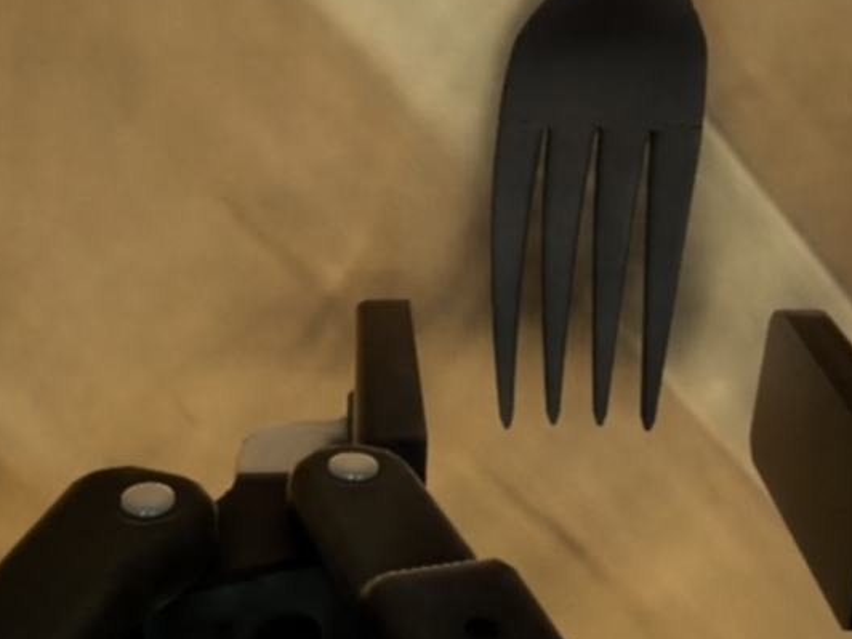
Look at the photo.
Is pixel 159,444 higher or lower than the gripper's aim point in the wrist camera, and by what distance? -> Seen from the wrist camera, pixel 159,444 sits off the gripper axis vertically, at 1.7cm down.
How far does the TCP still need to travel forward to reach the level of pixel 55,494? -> The axial distance from the jaws to pixel 55,494 is 1.4cm.
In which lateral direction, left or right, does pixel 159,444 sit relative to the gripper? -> To grasp pixel 159,444, the jaws have to slide left.
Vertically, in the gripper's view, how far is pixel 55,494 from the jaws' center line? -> Relative to where the jaws point in the wrist view, pixel 55,494 is 2.6cm down.
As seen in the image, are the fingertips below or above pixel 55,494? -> The fingertips appear above pixel 55,494 in the image.
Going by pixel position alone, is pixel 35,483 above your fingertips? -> No.
